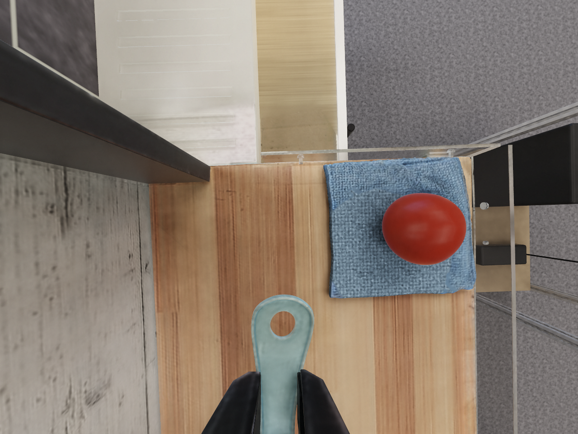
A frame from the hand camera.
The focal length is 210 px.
Pick the nearer of the light blue brush at <278, 388> and the white cabinet at <342, 110>.
[a] the white cabinet
[b] the light blue brush
-> [b]
Pick the nearer of the point at <367, 73> and the point at <416, 432>.
[a] the point at <416, 432>
[b] the point at <367, 73>
-> [a]
Pick the nearer of the point at <417, 299> and the point at <538, 415>.
[a] the point at <417, 299>
[b] the point at <538, 415>
-> [a]
Pick the nearer of the point at <565, 178> and the point at <365, 233>.
[a] the point at <365, 233>
[b] the point at <565, 178>
-> [a]
